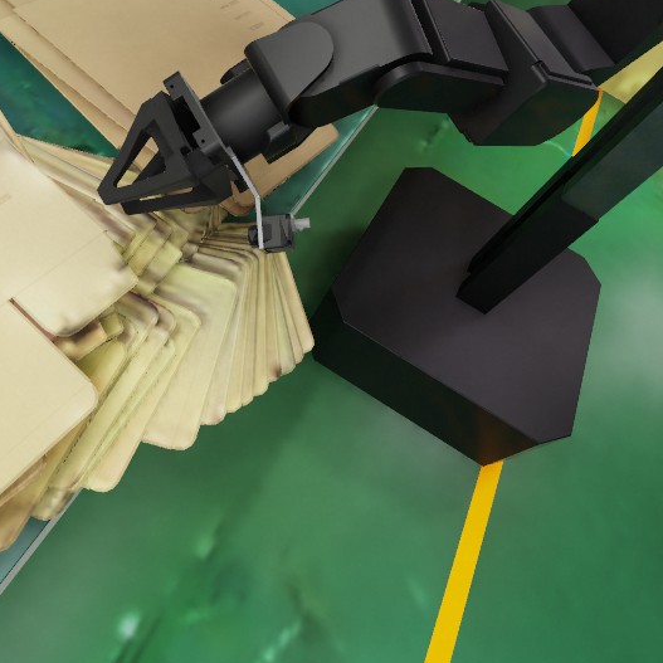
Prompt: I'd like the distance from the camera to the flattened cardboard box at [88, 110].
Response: 457 mm.

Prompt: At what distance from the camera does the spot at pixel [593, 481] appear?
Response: 1448 mm.

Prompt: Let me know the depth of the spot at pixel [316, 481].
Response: 1191 mm.

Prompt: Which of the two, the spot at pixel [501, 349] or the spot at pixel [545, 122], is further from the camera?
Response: The spot at pixel [501, 349].

